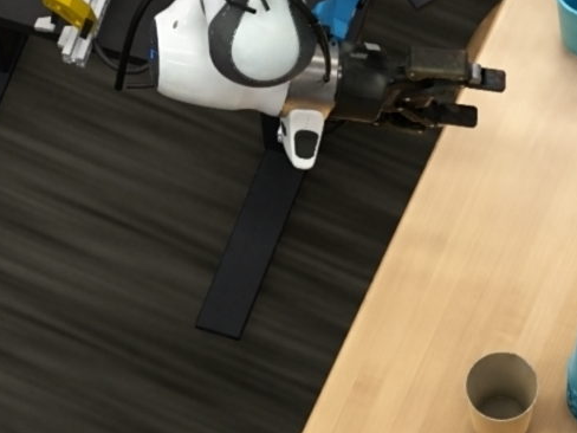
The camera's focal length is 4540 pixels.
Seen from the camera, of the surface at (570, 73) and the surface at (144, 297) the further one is the surface at (144, 297).
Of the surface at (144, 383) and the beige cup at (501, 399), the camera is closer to the beige cup at (501, 399).
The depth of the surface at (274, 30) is 4.20 metres.
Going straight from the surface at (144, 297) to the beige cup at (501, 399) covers 1.21 metres.
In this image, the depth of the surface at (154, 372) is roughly 5.62 metres.
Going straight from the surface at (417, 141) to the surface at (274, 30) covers 1.53 metres.
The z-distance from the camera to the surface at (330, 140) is 5.72 metres.
